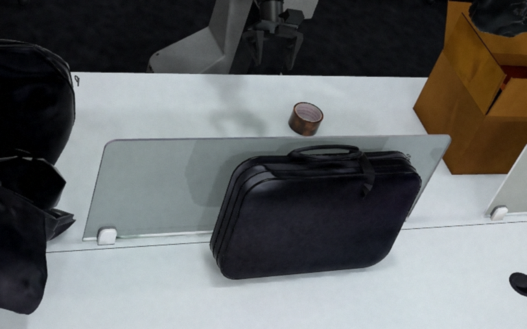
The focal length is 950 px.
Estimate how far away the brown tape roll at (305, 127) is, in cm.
257.4
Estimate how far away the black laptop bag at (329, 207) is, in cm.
216.7
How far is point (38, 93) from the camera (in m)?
1.783
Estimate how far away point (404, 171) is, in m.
2.078
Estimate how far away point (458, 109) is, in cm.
260.0
